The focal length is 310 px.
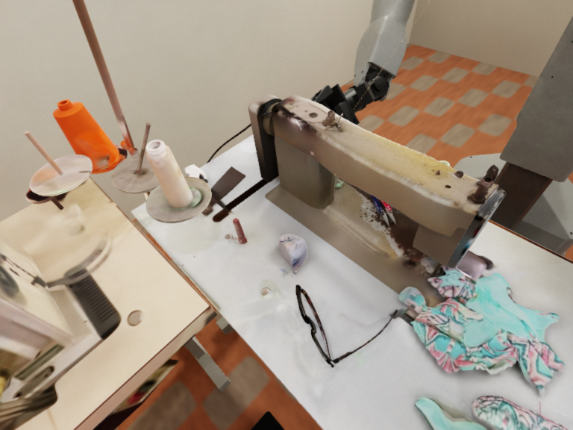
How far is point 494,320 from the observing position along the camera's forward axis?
519 millimetres

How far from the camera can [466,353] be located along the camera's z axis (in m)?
0.492

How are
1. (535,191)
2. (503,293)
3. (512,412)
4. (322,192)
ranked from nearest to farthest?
(512,412), (503,293), (322,192), (535,191)

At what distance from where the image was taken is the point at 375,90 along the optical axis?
772mm

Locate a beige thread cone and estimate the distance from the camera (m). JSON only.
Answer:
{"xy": [172, 174], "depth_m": 0.473}

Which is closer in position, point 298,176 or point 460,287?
point 460,287

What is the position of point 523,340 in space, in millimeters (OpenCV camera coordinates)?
(376, 199, 498)

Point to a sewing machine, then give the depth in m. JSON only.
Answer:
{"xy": [413, 249], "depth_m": 0.644}

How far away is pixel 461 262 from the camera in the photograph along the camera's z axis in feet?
2.025

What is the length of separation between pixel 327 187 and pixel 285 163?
0.355ft

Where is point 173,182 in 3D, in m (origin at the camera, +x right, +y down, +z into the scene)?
(-0.174, -0.050, 0.482)

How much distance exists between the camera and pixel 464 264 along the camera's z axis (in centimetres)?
61.4

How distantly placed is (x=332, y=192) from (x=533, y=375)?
46.8cm

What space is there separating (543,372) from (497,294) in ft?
0.406

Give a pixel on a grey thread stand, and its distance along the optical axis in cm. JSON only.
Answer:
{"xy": [139, 169], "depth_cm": 57.9}

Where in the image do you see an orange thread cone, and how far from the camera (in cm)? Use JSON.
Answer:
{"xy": [87, 139], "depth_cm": 61.3}

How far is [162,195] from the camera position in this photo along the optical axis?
54.5 centimetres

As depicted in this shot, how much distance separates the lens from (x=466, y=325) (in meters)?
0.517

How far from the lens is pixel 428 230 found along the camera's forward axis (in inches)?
19.77

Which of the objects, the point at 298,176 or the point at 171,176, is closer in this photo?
the point at 171,176

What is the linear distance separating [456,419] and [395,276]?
0.238m
